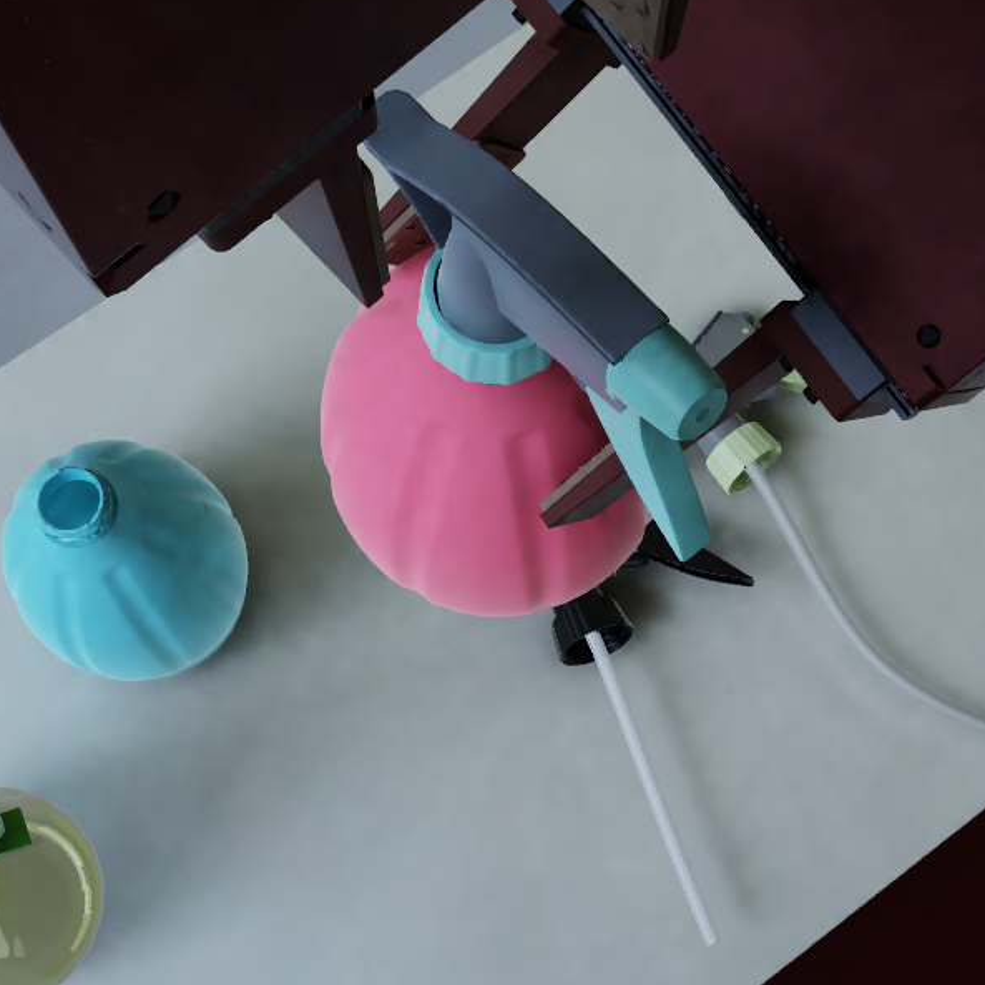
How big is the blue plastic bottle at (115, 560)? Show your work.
Physical span ≈ 9.5 cm
Opposite edges: (1, 560), (247, 560)
Span in the image = 247 − 1 = 246 px
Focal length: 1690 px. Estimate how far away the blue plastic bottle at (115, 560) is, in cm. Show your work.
Depth = focal length × physical span / span in the image = 1690 × 9.5 / 246 = 65.3 cm
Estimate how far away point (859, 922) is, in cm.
83.7
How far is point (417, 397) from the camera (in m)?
0.365
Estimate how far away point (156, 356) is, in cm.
73.9
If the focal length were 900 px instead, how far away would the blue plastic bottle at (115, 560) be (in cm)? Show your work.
Depth = focal length × physical span / span in the image = 900 × 9.5 / 246 = 34.8 cm
